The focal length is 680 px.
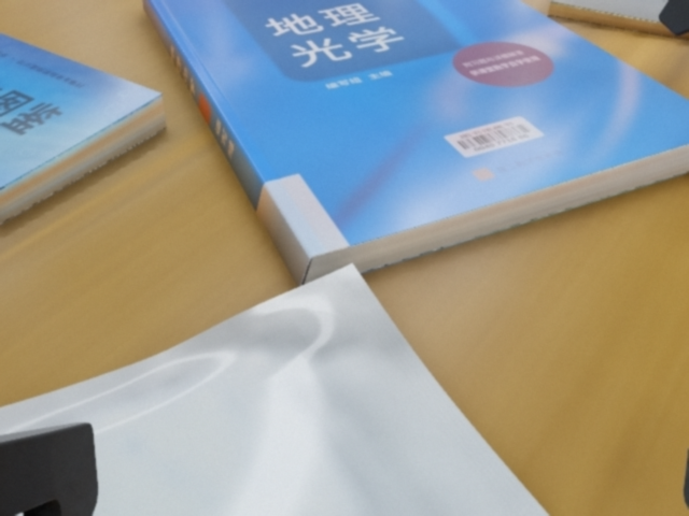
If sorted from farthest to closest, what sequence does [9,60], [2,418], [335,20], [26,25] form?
[26,25], [335,20], [9,60], [2,418]

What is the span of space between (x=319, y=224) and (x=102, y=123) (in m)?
0.120

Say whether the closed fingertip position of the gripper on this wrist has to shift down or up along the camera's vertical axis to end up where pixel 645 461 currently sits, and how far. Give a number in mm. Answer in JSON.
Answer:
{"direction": "down", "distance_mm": 24}

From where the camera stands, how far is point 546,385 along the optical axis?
0.705 ft

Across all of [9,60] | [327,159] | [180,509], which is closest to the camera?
[180,509]

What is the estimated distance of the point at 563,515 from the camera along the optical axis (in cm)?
18.2

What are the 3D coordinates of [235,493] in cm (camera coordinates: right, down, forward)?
(-2.8, 6.2, 17.8)

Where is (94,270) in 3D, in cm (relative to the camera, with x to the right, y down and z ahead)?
(-9.4, 0.5, 25.7)

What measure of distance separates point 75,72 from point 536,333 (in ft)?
0.838

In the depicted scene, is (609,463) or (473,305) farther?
(473,305)

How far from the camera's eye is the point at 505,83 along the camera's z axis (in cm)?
33.5

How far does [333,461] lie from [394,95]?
0.643 ft

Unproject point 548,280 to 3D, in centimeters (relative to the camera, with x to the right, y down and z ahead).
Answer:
(7.5, 0.8, 25.1)

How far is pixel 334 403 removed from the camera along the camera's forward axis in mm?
199

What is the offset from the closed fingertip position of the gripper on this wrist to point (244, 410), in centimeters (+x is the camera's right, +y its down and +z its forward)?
(-3.7, 1.0, 8.3)

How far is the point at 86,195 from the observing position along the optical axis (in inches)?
11.52

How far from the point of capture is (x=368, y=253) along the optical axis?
250 millimetres

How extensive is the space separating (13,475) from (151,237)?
190 mm

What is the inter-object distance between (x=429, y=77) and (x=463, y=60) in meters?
0.027

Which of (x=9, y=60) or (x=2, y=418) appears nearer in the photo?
(x=2, y=418)

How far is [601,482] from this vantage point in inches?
7.47

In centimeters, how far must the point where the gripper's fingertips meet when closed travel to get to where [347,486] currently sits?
6.9

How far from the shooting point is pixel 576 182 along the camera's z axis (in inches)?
10.86

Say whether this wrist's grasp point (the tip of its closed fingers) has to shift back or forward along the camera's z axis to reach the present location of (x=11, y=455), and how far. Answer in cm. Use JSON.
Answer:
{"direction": "back", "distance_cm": 2.8}

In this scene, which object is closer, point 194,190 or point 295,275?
point 295,275

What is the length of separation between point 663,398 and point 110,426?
0.547ft

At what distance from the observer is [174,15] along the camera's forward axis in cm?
39.8
